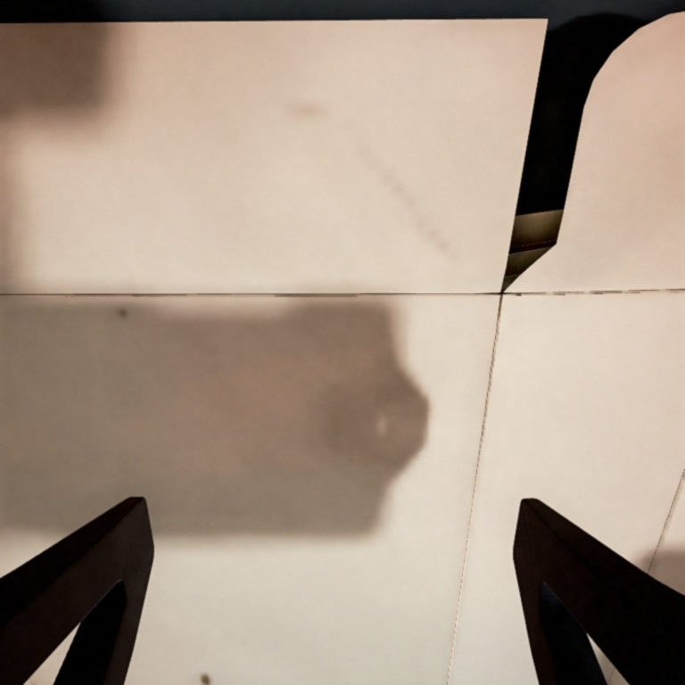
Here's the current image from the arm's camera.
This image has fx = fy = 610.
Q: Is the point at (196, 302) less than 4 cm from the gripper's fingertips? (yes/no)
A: No
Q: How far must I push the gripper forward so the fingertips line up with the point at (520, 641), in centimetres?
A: The point at (520, 641) is 4.1 cm ahead.
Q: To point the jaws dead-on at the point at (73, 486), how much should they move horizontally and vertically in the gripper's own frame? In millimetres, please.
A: Move 68 mm left and 22 mm down.
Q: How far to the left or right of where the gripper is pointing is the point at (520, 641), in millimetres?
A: Approximately 56 mm right.
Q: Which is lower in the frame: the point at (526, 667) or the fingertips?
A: In the frame, the point at (526, 667) appears lower than the fingertips.
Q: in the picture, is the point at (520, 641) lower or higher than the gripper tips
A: The point at (520, 641) is lower in the picture.
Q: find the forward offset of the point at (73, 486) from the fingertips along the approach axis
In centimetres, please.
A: The point at (73, 486) is 3.7 cm ahead.
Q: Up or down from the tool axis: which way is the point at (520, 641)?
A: It's down in the gripper's frame.
